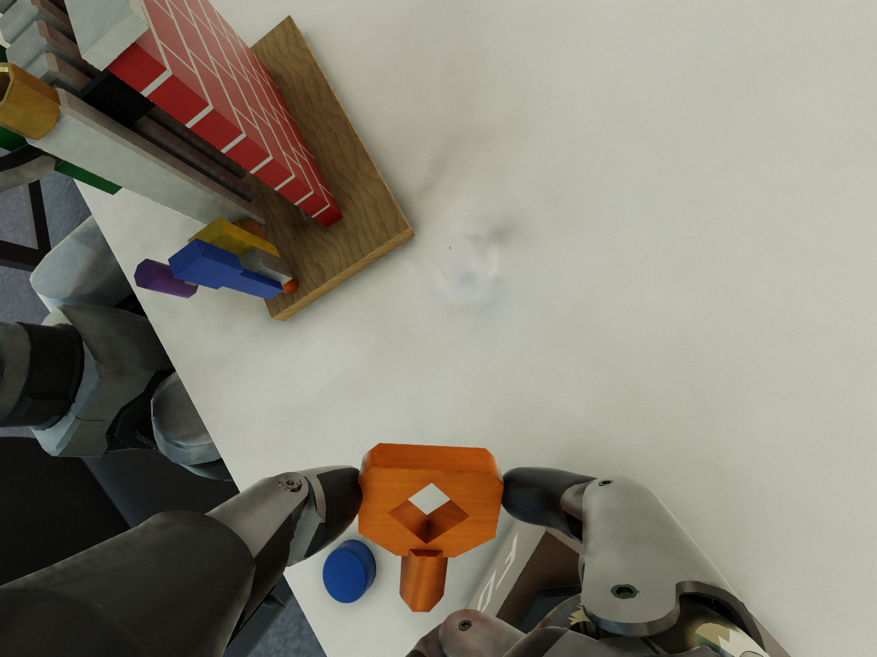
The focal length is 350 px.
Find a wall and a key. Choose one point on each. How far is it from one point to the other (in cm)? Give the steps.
Wall: at (251, 119), depth ≈ 17.7 cm
Key: at (394, 466), depth ≈ 8.3 cm
Gap across the image ≈ 16.3 cm
Depth gap = 17.7 − 8.3 = 9.4 cm
Total distance = √(gap across the image² + depth gap²) = √(16.3² + 9.4²) = 18.8 cm
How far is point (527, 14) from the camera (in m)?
0.239
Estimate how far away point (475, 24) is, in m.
0.249
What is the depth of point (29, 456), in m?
0.496
